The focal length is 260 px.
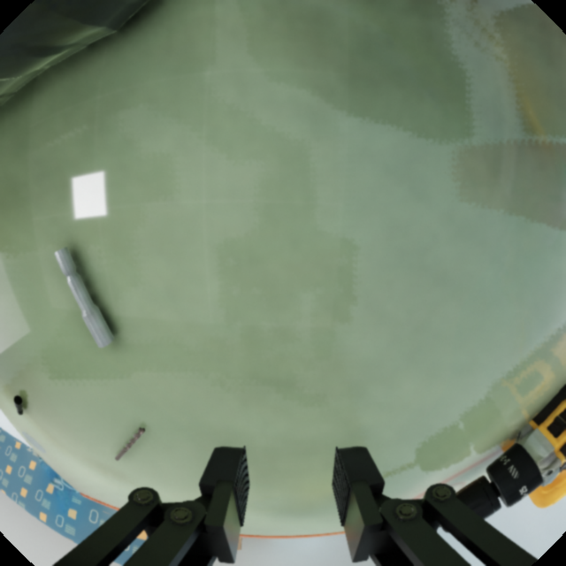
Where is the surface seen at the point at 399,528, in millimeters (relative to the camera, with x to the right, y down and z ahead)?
(22, 47, 30)

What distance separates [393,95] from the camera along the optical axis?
0.052 meters

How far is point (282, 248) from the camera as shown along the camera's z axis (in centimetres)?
6.9

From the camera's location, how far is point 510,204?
6.1 centimetres

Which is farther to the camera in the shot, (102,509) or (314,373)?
(102,509)

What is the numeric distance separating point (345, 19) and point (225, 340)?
10.4 centimetres

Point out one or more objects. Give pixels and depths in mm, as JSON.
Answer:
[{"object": "metal socket adaptor", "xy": [96, 329], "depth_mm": 72}]

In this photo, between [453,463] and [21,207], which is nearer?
[21,207]

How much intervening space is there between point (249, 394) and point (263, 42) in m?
0.112

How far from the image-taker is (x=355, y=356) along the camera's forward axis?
0.083 metres

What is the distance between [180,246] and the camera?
68 mm

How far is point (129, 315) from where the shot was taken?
7.7 cm

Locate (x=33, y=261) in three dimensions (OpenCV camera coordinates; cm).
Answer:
(-10.0, -0.9, 6.9)

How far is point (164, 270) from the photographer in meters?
0.071

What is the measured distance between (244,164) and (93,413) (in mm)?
143

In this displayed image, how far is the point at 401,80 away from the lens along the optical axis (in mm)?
50

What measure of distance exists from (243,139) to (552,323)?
0.161 m
